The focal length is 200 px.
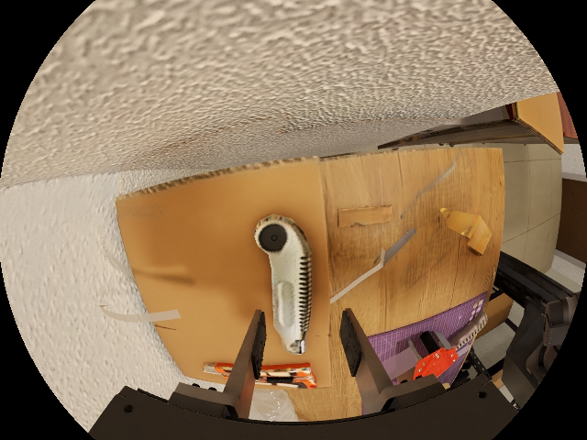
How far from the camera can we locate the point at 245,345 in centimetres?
9.5

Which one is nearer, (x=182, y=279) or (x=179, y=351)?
(x=182, y=279)

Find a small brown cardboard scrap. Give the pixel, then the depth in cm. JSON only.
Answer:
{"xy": [345, 218], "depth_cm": 25.8}

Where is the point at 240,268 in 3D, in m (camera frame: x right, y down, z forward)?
(-0.050, 0.046, 0.187)

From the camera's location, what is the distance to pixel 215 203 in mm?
175

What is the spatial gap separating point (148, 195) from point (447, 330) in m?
0.551

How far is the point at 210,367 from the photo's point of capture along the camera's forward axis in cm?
21.9

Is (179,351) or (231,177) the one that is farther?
(179,351)

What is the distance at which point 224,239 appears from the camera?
18.2 centimetres

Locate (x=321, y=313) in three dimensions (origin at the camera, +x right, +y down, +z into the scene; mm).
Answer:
(29, 95, 193)

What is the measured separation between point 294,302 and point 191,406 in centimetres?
13.5

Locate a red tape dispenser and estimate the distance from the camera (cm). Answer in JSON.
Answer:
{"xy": [408, 365], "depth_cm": 26.4}

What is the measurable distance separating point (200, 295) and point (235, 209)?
0.356ft

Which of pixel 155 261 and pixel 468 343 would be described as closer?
pixel 155 261

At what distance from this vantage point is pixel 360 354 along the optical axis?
0.089 meters

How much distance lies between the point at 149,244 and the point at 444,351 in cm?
47.9

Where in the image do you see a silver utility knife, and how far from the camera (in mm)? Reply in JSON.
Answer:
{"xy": [290, 271], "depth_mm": 169}

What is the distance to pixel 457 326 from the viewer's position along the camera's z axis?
29.3 cm

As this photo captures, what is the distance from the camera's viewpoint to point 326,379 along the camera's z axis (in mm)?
219

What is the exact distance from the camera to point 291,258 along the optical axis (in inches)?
6.54
